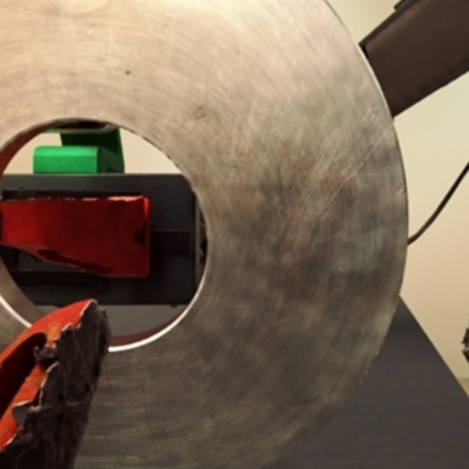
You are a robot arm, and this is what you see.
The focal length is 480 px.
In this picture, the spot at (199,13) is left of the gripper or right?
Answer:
left
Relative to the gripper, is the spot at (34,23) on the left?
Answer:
Yes.
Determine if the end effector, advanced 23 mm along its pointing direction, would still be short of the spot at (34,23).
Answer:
Yes.
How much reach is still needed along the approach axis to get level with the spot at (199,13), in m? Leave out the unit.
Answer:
0.037
